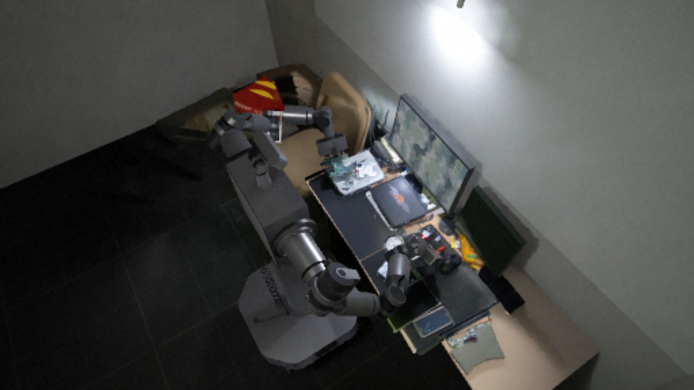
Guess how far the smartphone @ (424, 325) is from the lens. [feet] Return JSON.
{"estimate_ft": 6.1}

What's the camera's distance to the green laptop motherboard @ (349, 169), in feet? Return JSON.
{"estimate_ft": 7.4}

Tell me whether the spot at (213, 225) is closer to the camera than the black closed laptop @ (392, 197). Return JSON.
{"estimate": false}

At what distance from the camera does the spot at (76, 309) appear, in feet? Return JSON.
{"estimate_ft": 9.1}

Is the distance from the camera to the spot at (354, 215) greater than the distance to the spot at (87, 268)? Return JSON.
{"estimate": false}

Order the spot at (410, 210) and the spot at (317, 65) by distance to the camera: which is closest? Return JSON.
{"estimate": "spot at (410, 210)"}

